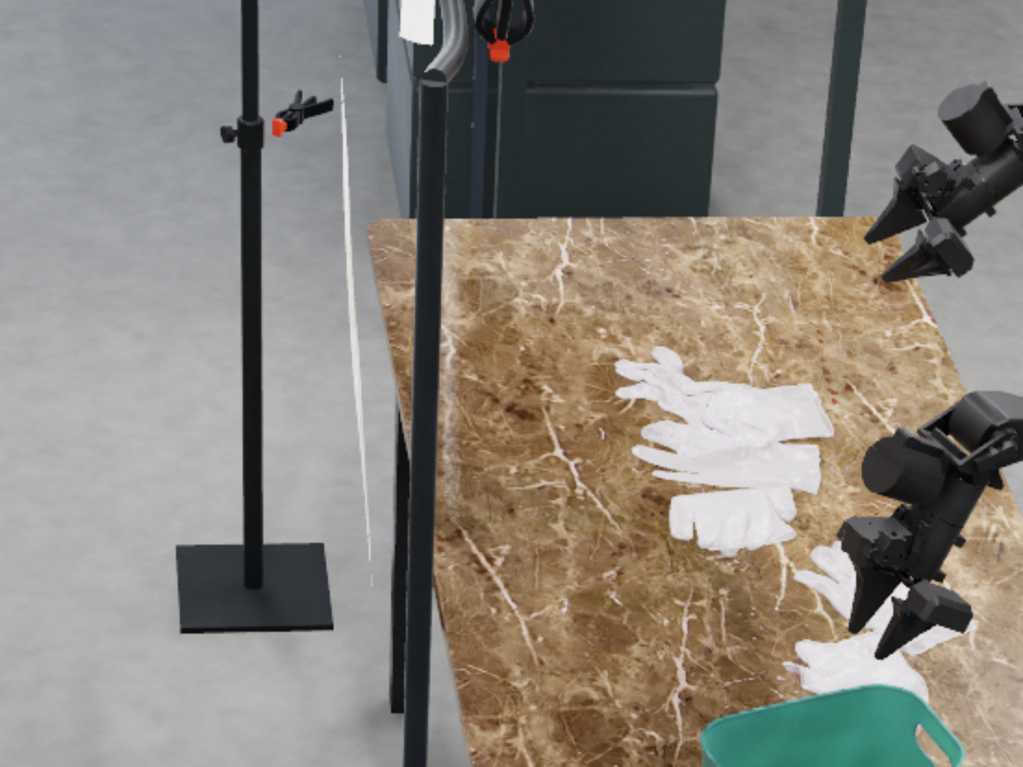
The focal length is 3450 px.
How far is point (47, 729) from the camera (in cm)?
478.5
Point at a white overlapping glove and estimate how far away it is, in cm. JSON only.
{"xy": [777, 419], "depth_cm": 417.0}
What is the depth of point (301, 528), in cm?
524.9
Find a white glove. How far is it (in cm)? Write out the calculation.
Pixel: (727, 456)
Edges: (654, 441), (818, 464)
Size in the image = √((818 - 654)² + (464 - 441)²) = 166 px
True size ≈ 19.9 cm
Depth = focal length · true size / size in the image = 3450 · 19.9 / 166 = 413.6 cm
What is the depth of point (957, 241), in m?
3.842
